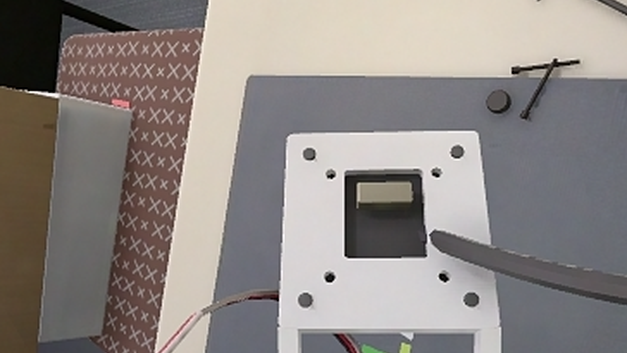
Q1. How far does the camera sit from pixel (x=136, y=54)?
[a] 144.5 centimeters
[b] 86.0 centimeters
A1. b

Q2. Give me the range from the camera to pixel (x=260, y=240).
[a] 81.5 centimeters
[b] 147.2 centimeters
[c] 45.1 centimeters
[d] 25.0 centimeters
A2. c

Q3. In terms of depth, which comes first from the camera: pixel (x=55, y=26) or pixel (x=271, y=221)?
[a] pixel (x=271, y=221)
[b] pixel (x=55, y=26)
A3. a

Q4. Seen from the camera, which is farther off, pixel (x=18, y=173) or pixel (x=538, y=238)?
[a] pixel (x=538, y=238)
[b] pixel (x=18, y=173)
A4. b

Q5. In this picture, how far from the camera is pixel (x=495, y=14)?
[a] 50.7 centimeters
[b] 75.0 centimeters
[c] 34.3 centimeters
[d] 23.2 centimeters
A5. c

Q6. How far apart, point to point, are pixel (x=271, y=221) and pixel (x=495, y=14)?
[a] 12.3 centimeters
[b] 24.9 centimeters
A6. b

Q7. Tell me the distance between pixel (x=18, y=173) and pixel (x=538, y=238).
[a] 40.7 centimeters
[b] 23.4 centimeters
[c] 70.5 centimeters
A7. c

